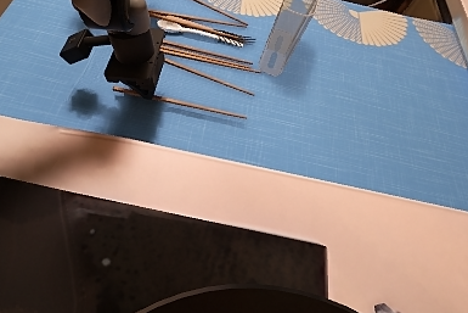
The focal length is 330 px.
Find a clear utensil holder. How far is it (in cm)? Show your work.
Position in the image: (288, 14)
Opposite edges: (277, 14), (307, 26)
Size in pixels = √((307 - 277)² + (26 - 14)²) = 32 px
Real size ≈ 5.2 cm
Distance from the camera = focal length · real size / size in pixels = 330 · 5.2 / 32 = 53.6 cm
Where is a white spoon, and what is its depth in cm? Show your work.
Position in the image: (162, 23)
Opposite edges: (157, 23), (242, 45)
Size in pixels = √((242 - 157)² + (45 - 23)²) = 88 px
Real size ≈ 17.6 cm
Distance from the camera = focal length · real size / size in pixels = 330 · 17.6 / 88 = 66.0 cm
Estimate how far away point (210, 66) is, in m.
0.630
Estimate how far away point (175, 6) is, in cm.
69.8
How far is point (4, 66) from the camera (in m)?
0.560
